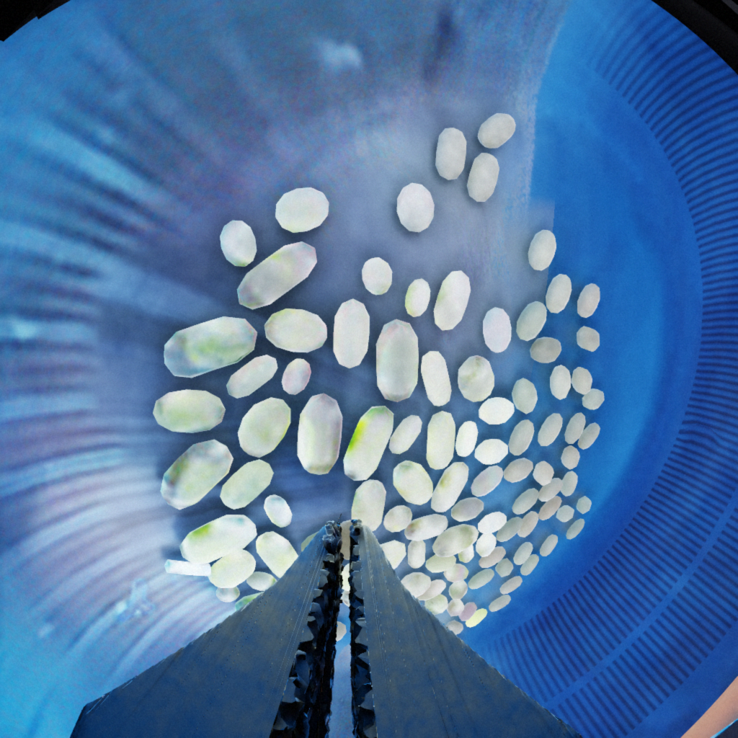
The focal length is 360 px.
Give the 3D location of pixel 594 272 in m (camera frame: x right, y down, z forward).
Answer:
(0.083, -0.036, 0.114)

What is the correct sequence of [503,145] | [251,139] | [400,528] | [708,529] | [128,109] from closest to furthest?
[128,109] < [251,139] < [503,145] < [400,528] < [708,529]

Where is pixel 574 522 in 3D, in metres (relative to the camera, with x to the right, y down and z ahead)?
(0.110, 0.083, 0.162)

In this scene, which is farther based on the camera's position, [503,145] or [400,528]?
[400,528]

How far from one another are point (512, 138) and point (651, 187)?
0.083 m

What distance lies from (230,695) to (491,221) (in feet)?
0.370

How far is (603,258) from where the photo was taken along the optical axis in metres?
0.114

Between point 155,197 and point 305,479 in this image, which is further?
point 305,479

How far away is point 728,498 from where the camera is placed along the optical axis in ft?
0.452

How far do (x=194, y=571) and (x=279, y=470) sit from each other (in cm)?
4.3

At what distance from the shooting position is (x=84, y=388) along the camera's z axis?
6.3 cm

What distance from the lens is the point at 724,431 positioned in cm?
14.5

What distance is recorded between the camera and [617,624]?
15.4 centimetres

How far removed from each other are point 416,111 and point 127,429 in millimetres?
106

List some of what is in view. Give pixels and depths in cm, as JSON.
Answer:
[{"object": "shelled bean", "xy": [395, 350], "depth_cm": 8.6}]

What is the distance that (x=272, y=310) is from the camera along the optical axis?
0.081 meters

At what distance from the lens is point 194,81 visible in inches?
1.90

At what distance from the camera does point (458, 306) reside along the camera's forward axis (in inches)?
3.52
